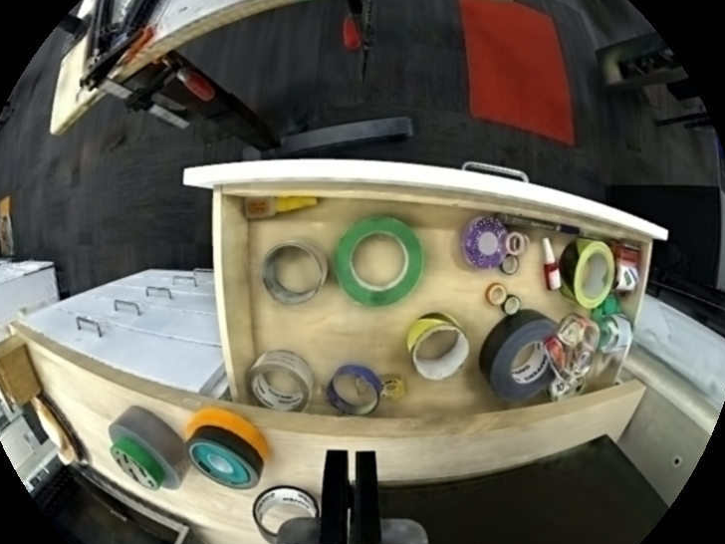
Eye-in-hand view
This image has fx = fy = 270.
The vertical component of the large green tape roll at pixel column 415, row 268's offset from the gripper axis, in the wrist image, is 1.4 cm up.
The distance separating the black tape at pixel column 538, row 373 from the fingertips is 43.2 cm.
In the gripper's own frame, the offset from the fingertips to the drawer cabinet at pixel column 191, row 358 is 27.6 cm left, 13.9 cm down and 27.9 cm forward.
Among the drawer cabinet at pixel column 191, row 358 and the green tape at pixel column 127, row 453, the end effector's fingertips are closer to the green tape.
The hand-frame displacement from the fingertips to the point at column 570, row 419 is 31.2 cm right, 17.7 cm down and 14.3 cm forward.
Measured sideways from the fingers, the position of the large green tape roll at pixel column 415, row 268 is 8.1 cm right.
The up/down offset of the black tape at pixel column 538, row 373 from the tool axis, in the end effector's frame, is 15.9 cm down.
